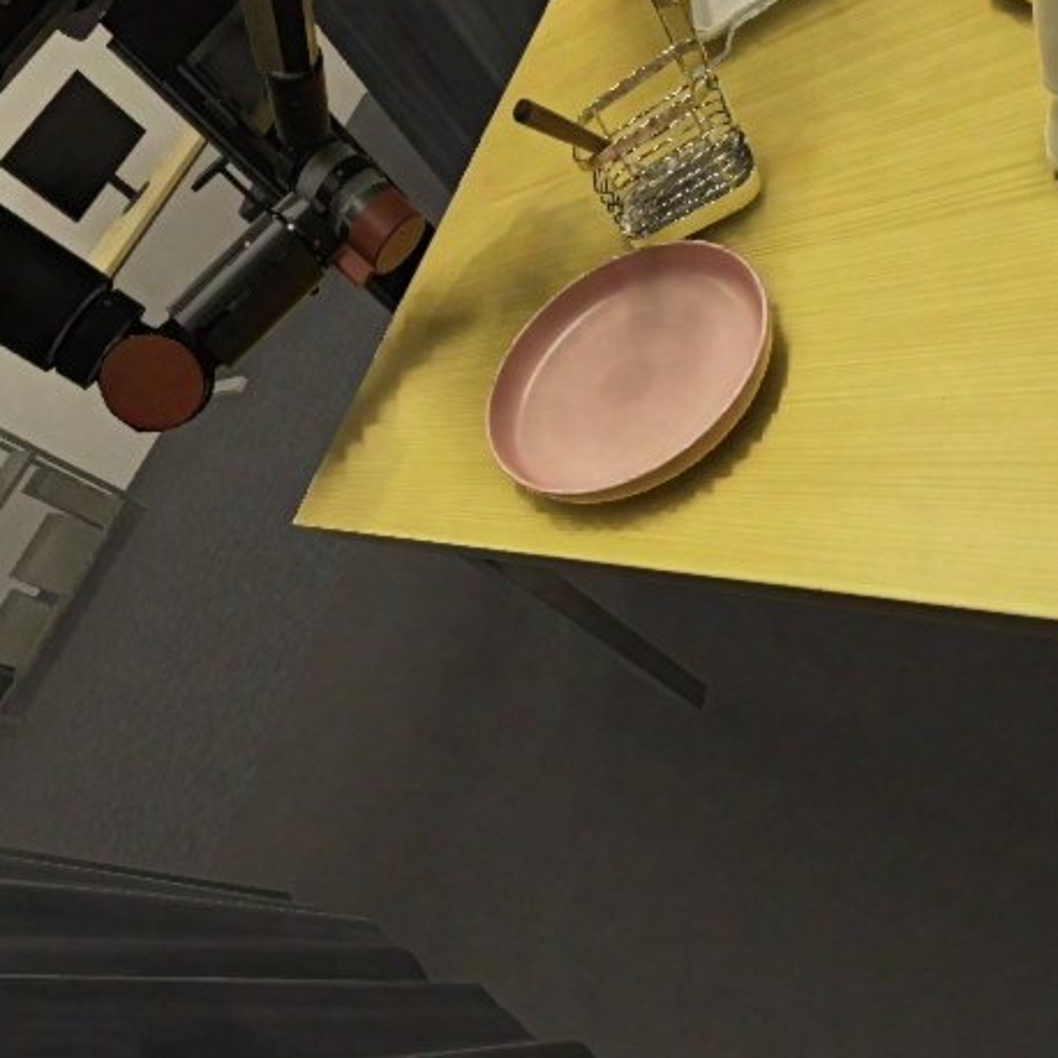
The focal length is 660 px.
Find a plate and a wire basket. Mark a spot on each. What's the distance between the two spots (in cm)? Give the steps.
Plate: pixel (560, 410), depth ~ 50.3 cm
Wire basket: pixel (682, 199), depth ~ 52.3 cm
Difference in the image plane ~ 19.5 cm
Depth difference = 52.3 - 50.3 = 2.0 cm
Straight-line distance = sqrt(difference in the image plane**2 + depth difference**2) = sqrt(19.5**2 + 2.0**2) = 19.6 cm
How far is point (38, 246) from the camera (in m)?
0.575
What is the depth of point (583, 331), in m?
0.532
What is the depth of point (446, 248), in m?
0.775
